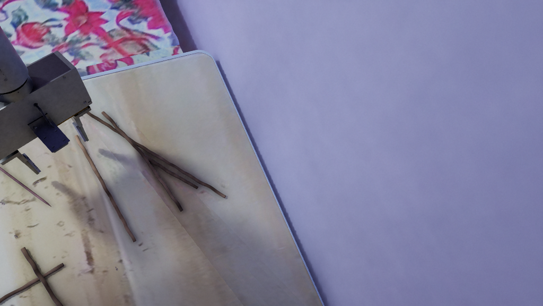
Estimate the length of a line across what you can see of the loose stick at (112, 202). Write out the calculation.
Real span ≈ 21.1 cm
Edge pixels: (75, 135), (134, 241)
Apparent span = √((134 − 75)² + (241 − 135)²) = 121 px
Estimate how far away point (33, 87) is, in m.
0.453
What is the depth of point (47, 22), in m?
0.753
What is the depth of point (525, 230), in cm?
25.9
